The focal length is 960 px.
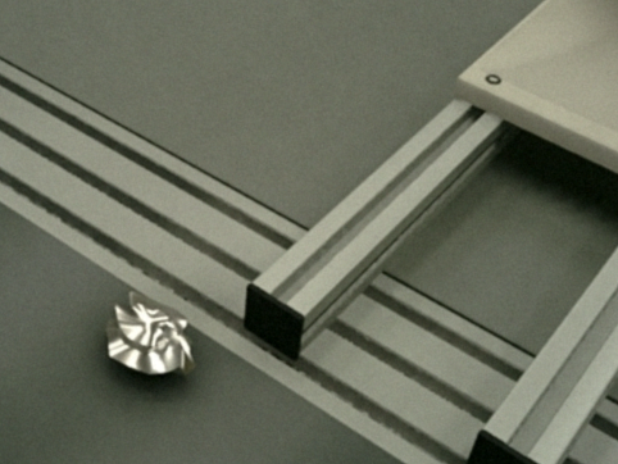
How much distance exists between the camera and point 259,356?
0.43m

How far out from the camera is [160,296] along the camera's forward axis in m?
0.45

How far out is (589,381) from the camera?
40.4 cm

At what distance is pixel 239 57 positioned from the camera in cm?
60.3

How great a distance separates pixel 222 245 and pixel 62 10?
24.0 centimetres

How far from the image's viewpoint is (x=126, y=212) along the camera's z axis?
1.594 feet

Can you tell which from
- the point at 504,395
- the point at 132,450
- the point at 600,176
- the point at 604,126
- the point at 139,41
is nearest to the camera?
the point at 132,450

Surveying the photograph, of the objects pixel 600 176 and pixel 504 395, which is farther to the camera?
pixel 600 176

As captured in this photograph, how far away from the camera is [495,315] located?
466 mm

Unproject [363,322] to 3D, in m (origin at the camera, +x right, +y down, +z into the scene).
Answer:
(0.025, 0.042, 0.452)

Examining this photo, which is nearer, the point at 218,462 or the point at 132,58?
the point at 218,462

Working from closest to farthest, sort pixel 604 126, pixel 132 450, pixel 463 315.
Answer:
1. pixel 132 450
2. pixel 463 315
3. pixel 604 126

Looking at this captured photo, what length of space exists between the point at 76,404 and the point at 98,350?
0.03 m

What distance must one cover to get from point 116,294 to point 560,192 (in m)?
0.26

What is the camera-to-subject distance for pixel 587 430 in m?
0.42

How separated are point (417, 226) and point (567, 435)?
0.461 ft

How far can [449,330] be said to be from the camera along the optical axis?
1.498ft

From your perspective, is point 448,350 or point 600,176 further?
point 600,176

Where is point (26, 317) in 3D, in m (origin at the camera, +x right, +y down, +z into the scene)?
(-0.128, 0.039, 0.425)

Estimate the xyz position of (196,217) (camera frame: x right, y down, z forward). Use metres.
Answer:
(-0.058, -0.008, 0.490)

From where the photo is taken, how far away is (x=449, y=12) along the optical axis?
677 mm

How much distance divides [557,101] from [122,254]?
0.792 ft

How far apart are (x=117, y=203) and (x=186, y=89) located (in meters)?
0.11
